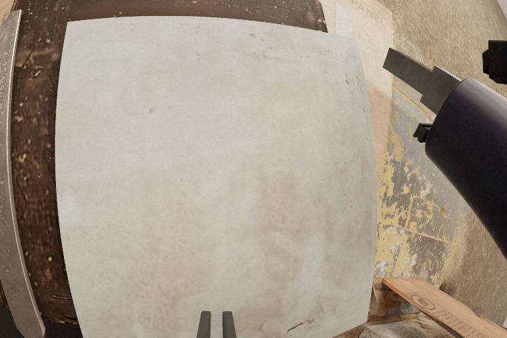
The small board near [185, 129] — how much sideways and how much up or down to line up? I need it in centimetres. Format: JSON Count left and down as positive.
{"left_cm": 2.0, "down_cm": -8.9}

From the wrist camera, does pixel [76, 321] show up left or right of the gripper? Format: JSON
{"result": "left"}

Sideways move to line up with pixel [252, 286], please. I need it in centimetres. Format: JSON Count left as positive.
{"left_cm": -2.4}

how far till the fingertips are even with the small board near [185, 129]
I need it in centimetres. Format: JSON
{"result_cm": 6.7}

